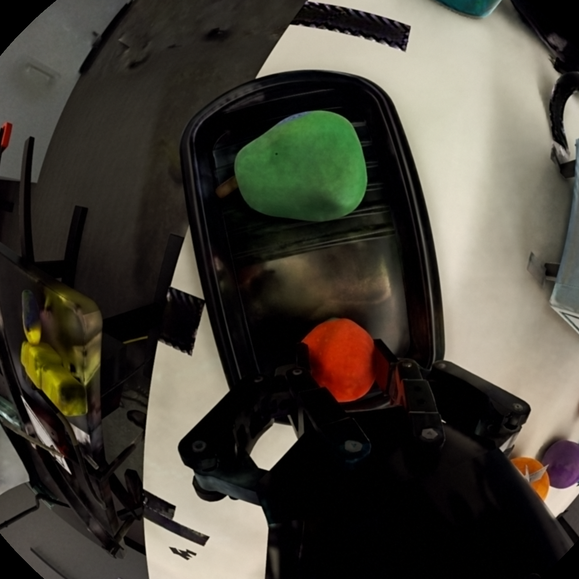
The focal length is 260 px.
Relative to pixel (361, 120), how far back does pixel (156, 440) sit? 2.2 inches.
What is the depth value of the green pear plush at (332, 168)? 5.0 inches.
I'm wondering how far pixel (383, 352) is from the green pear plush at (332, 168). 4.2 inches.
